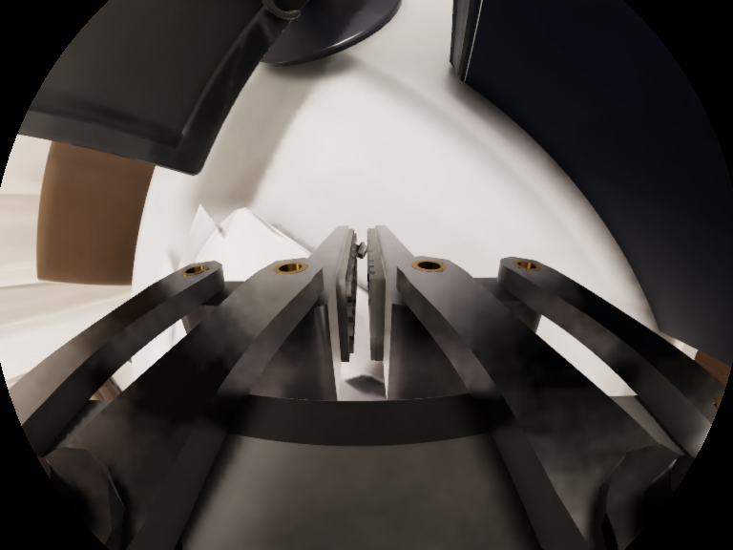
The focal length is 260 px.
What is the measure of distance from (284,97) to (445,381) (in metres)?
0.288

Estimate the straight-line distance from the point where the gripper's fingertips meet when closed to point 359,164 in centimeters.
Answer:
14.2

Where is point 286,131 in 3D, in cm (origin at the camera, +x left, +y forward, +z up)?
(8.0, 22.4, 14.3)

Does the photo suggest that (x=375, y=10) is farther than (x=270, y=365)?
Yes

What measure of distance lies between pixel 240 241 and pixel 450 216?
17.7cm

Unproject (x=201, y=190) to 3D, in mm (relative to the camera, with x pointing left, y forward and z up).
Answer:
(194, 253, 100)

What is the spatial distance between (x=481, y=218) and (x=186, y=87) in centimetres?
24.7

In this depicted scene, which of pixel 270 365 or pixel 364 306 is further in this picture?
pixel 364 306

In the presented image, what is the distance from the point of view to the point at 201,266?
0.044 metres

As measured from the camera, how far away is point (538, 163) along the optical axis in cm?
18.1

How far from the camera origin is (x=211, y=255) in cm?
20.6

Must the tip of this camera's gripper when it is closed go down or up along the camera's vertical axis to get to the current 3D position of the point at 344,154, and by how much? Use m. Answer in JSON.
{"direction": "up", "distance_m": 0.101}

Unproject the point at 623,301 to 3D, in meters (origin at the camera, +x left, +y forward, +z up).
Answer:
(-0.266, 0.173, -0.027)

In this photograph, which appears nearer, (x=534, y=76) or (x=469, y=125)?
(x=534, y=76)

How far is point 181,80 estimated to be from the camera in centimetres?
10.6

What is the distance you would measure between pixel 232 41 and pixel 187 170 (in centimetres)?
10.2

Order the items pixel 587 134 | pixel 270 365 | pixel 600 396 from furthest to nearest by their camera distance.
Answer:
pixel 587 134
pixel 270 365
pixel 600 396

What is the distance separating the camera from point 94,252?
1.298 ft

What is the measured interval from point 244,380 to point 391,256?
0.048 metres

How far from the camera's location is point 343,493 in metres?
0.014

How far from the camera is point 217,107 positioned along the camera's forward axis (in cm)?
13.7

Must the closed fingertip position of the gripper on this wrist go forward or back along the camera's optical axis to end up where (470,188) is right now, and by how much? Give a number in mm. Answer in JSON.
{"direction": "forward", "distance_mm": 94}

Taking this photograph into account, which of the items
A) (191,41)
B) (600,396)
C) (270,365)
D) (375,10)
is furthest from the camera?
(375,10)

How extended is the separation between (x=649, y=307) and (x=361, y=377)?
0.325m

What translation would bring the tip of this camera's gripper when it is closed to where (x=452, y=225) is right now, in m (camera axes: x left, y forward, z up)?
(-0.074, 0.101, 0.033)

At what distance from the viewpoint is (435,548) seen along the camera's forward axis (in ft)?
0.030

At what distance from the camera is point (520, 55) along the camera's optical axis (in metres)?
0.106
